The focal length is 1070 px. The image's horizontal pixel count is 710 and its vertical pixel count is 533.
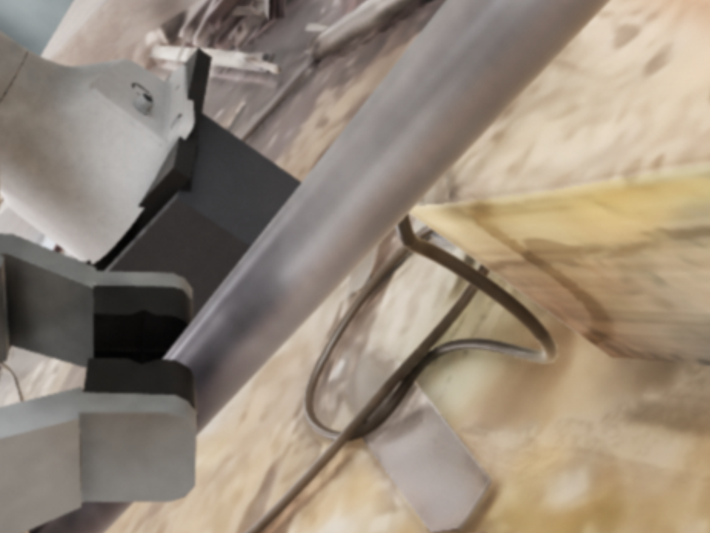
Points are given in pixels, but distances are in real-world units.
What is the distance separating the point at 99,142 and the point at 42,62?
0.084 m

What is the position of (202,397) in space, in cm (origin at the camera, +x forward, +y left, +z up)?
(17.6, 2.5, -2.2)

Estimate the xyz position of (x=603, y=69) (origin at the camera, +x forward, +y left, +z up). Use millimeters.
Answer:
(421, -92, 75)

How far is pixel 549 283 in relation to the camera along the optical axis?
484mm

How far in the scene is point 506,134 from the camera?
1.459 ft

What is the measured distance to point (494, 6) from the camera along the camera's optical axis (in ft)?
0.498

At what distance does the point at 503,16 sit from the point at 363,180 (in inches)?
1.20

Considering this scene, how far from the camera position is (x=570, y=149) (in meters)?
0.402

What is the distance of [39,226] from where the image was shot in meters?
0.891

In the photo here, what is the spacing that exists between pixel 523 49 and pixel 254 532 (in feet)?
1.916

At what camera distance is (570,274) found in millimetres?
462

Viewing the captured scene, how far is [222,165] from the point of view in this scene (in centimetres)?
90.8

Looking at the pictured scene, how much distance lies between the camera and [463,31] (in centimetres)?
15.4

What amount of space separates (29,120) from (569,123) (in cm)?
52.3
